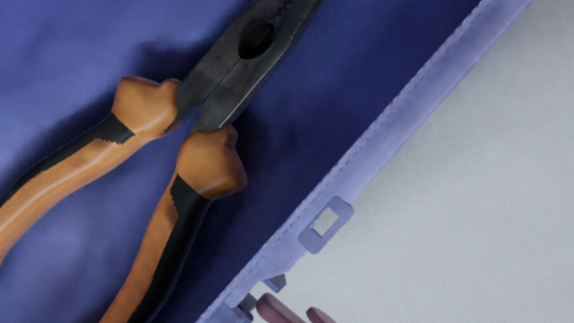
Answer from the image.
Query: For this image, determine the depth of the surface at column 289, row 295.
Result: 24.6 cm
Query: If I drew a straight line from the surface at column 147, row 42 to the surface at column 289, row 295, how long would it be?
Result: 8.2 cm
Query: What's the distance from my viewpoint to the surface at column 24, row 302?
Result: 25.9 cm
